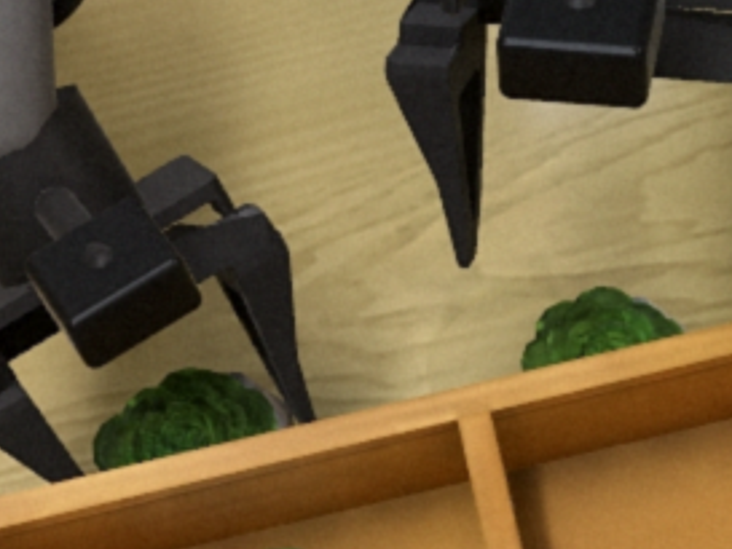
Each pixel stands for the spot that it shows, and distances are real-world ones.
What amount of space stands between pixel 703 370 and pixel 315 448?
0.098m

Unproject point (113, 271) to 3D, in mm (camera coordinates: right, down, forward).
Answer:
(-77, -1, 1023)

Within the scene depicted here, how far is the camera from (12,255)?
109.7 centimetres

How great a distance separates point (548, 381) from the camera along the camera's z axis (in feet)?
2.699

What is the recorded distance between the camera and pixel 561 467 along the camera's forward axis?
0.860 meters

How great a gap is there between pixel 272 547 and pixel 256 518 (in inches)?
0.44

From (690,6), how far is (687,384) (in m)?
0.176

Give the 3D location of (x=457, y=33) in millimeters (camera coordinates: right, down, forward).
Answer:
(28, -73, 1010)

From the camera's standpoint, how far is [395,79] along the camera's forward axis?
99.7 cm

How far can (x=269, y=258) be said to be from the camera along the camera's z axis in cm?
110.3

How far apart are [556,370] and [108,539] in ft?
0.403

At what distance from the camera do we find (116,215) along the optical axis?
1.041 m

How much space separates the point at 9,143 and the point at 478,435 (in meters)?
0.309

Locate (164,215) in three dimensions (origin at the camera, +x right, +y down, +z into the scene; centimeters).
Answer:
(-6.6, -1.9, 109.4)

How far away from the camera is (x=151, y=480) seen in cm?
82.6

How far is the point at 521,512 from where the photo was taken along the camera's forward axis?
857 millimetres

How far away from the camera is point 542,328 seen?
48.11 inches

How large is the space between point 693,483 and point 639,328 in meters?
0.354
